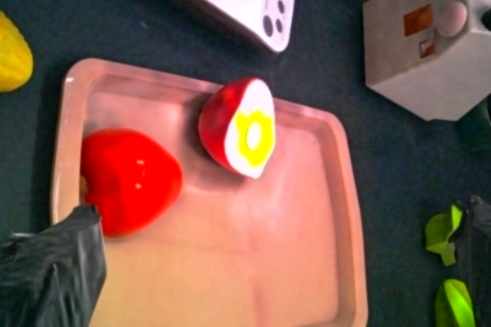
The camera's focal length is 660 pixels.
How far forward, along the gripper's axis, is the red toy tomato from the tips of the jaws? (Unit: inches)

5.6

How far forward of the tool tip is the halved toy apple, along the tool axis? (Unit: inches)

7.9

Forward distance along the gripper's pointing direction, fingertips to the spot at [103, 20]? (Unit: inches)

9.0

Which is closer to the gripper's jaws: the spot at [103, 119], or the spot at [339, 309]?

spot at [103, 119]

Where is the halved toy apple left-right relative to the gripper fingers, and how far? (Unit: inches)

0.6 to the left

